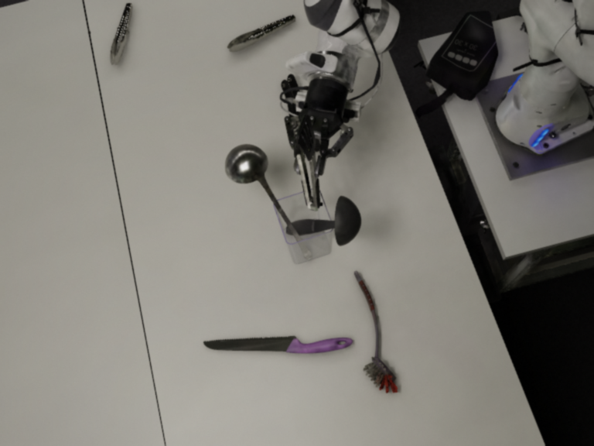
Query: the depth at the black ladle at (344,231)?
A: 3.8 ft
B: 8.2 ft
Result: A
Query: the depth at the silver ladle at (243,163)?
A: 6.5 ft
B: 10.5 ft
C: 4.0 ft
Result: C
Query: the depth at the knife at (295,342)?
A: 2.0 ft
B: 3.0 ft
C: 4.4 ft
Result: C
